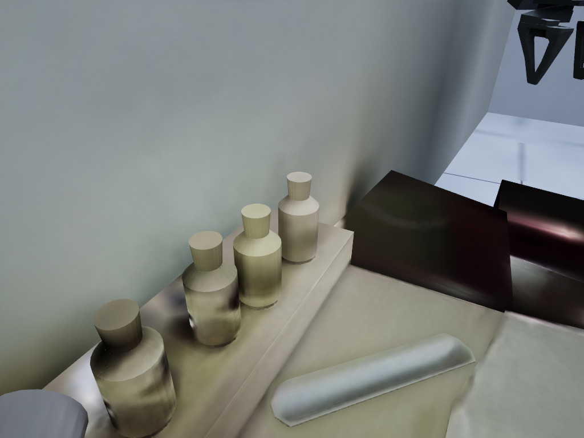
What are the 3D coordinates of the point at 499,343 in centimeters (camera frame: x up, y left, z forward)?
(-6.9, -11.6, 21.7)

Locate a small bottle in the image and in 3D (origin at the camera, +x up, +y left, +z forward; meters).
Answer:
[133, 399], at (-0.061, 0.053, 0.131)

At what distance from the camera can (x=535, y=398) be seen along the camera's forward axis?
18.7 centimetres

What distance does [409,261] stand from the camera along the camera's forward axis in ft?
1.250

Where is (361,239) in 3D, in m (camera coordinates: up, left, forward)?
(-0.021, -0.073, 0.413)

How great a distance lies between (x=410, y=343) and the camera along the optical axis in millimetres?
217

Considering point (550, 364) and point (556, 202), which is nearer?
point (550, 364)

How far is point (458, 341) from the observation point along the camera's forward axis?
8.57 inches

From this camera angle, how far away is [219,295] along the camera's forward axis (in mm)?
164

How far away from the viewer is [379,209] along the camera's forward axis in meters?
0.468

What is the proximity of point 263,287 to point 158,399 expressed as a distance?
0.071m

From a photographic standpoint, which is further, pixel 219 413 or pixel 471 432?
pixel 471 432

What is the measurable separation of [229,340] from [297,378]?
1.68 inches

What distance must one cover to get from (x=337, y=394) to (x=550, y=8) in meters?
0.581

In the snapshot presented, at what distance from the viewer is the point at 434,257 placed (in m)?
0.387

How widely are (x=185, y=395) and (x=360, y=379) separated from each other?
8.5 centimetres

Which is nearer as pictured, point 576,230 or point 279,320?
point 279,320

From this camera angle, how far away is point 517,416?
179 millimetres
